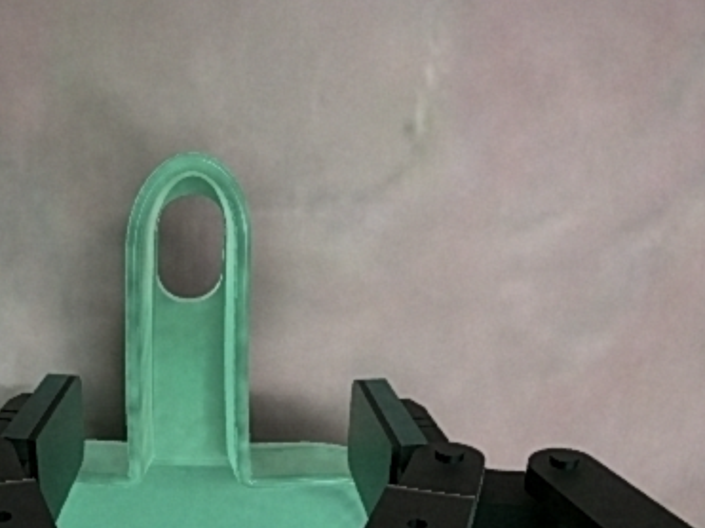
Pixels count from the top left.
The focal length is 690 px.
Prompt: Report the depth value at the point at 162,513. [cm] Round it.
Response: Around 19 centimeters.

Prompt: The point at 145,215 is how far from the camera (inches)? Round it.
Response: Around 5 inches.

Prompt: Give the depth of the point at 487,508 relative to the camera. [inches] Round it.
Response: Around 4 inches.

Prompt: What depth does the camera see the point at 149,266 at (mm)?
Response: Around 147 millimeters.

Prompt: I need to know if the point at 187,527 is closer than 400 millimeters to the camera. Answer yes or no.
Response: Yes.

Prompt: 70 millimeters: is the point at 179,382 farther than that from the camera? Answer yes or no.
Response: Yes.

